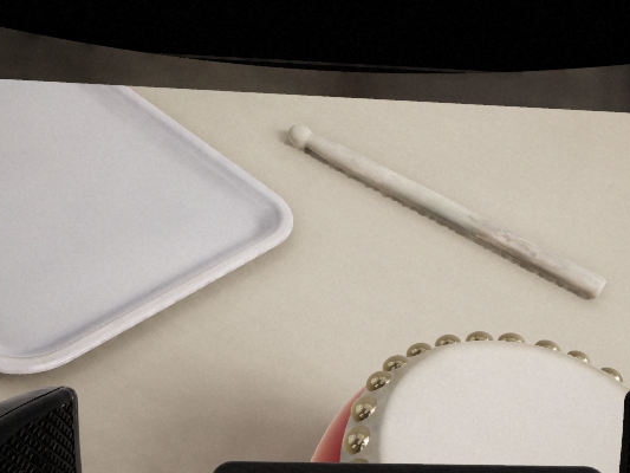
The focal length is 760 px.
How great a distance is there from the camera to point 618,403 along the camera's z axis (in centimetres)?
24.6

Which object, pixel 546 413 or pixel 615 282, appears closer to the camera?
pixel 546 413

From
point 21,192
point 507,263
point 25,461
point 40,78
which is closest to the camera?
point 40,78

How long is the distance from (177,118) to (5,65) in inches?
20.42

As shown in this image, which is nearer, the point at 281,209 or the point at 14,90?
the point at 281,209

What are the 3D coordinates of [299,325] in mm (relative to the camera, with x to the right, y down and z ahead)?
(-8, 46, 394)

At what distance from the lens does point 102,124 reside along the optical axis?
1.635ft

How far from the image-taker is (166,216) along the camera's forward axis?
1.438ft

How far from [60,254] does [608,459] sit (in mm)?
288

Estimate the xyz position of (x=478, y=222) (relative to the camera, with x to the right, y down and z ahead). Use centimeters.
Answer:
(10.1, -0.8, 46.8)

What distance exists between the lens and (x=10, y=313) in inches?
14.37

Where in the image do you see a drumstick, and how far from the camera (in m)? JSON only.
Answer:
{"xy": [521, 252], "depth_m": 0.458}

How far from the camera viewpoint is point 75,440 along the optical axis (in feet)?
0.43

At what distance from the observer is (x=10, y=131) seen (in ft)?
1.56

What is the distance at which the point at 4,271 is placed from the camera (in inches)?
15.17

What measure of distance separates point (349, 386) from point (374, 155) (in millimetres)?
209

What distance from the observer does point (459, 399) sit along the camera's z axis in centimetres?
23.5
